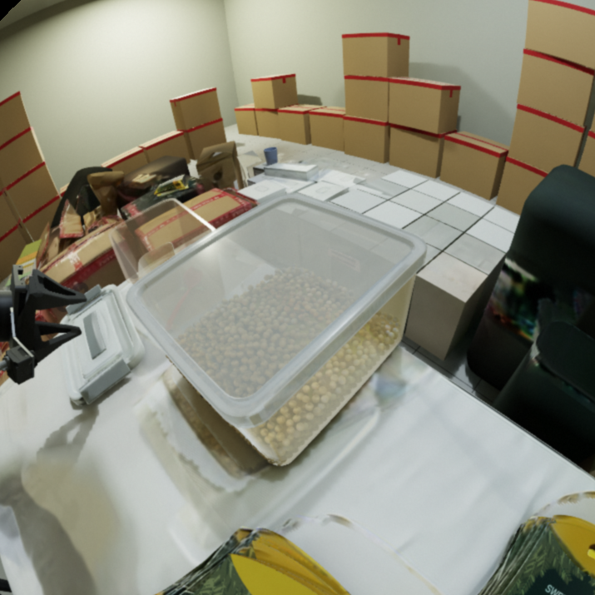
Q: Quick one: depth of the spot at pixel (22, 304)? Answer in cm. Round it. Reply in plain English.
A: The z-distance from the camera to the spot at pixel (22, 304) is 28 cm.
Q: Which one is closer to the lens, the white lid @ (98, 347) or the spot at pixel (582, 305), in this image? Reply in plain English.
A: Looking at the white lid @ (98, 347) and the spot at pixel (582, 305), the camera sits closer to the white lid @ (98, 347).
Q: Give me the direct distance from the white lid @ (98, 347) to the spot at pixel (111, 256). Answer in cm. Round it. Reply in plain English.
A: The straight-line distance between the white lid @ (98, 347) and the spot at pixel (111, 256) is 120 cm.
Q: Estimate the distance from the camera to the spot at pixel (389, 210). Answer in cm. Round it. Reply in plain English.
A: The spot at pixel (389, 210) has a depth from the camera of 146 cm.
Q: How much extra depth does the spot at pixel (409, 220) have over the spot at pixel (440, 288)? Answer in cm. Round it. Reply in plain English.
A: Along the viewing axis, the spot at pixel (409, 220) lies beyond the spot at pixel (440, 288) by 34 cm.
Q: For this photo, is the spot at pixel (270, 550) or the spot at pixel (111, 256) closer to the camera? Reply in plain English.
A: Looking at the spot at pixel (270, 550) and the spot at pixel (111, 256), what sits nearer the lens is the spot at pixel (270, 550).
Q: how far between the spot at pixel (582, 305) and the spot at pixel (440, 288)
Answer in cm. Round it. Reply in plain English.
A: The vector from the spot at pixel (582, 305) to the spot at pixel (440, 288) has a length of 50 cm.
